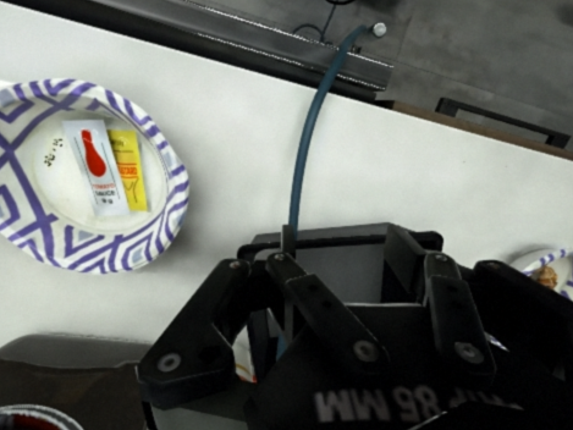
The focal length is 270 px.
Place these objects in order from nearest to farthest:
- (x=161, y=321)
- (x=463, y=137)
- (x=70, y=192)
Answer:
(x=70, y=192), (x=463, y=137), (x=161, y=321)

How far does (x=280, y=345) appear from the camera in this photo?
26.4 centimetres

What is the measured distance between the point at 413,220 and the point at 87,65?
316mm

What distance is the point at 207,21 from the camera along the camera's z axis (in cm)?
24.5

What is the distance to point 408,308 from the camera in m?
0.094

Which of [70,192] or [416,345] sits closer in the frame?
[416,345]

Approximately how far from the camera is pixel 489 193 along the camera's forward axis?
0.940 ft

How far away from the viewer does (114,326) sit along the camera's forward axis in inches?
11.69

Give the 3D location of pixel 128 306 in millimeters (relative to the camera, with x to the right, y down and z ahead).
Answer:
(-166, 96, 289)

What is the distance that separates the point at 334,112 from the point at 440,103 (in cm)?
22.7

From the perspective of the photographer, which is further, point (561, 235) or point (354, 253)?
point (561, 235)

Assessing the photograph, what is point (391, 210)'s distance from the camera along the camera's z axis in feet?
0.921

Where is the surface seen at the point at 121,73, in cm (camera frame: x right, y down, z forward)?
(-12.5, -10.7, 20.7)

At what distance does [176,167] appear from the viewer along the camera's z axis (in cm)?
20.3

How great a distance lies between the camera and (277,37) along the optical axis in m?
0.256

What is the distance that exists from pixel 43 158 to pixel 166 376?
245 millimetres

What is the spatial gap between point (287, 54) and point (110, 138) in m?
0.175
